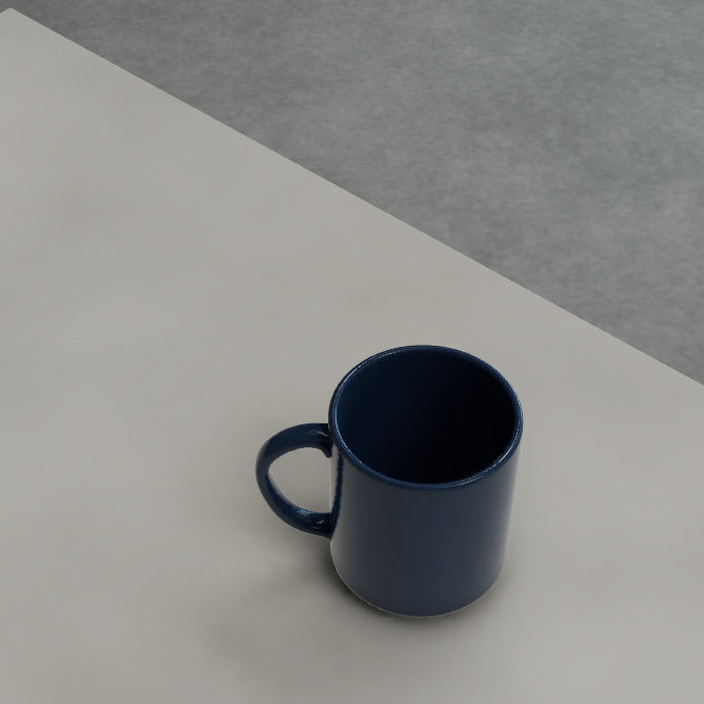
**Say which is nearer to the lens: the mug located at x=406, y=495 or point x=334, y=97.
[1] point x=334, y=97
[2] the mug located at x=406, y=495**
2

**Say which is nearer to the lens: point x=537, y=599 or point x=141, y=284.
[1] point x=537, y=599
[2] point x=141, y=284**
1

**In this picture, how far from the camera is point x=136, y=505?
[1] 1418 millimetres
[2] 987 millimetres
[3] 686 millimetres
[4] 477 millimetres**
3

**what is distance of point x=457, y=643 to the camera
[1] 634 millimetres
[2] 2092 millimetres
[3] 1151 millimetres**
1

